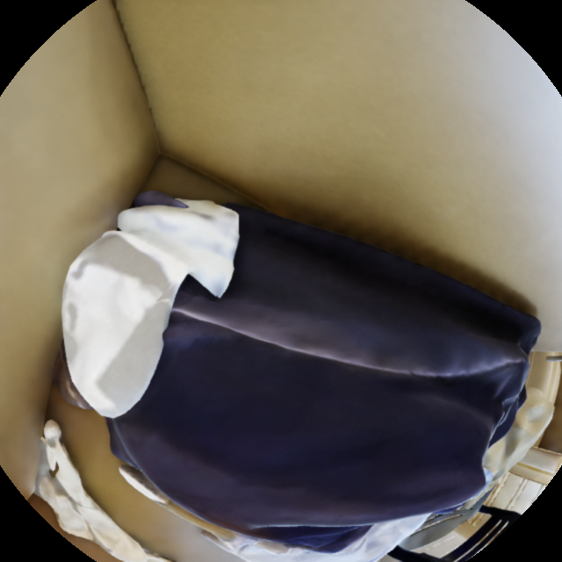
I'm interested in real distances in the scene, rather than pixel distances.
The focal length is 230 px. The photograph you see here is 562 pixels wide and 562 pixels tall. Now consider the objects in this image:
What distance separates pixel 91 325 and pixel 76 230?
3.34 inches

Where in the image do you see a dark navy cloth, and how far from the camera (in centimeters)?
(307,371), 11.6 centimeters

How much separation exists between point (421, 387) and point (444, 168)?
12.9cm

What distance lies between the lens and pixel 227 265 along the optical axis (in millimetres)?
165

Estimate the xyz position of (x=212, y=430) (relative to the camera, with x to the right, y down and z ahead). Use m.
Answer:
(-0.037, 0.080, 0.102)

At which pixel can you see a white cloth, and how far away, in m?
(109, 305), 0.103 m

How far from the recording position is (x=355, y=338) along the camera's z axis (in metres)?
0.144

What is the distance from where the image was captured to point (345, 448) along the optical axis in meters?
0.087

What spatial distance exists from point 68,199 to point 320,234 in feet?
0.614

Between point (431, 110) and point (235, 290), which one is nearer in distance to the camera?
point (431, 110)

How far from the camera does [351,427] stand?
3.56 inches

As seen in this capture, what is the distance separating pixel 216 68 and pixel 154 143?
12.4 centimetres

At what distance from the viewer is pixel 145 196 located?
0.627 ft

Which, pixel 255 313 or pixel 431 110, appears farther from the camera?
pixel 255 313

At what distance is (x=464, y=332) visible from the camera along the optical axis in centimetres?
12.0

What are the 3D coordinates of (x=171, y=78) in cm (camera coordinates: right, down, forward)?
(-7.9, -14.6, 10.8)

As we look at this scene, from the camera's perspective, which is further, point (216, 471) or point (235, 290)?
point (235, 290)

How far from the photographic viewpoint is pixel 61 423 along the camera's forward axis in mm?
133

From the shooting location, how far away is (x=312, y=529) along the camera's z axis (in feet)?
0.356
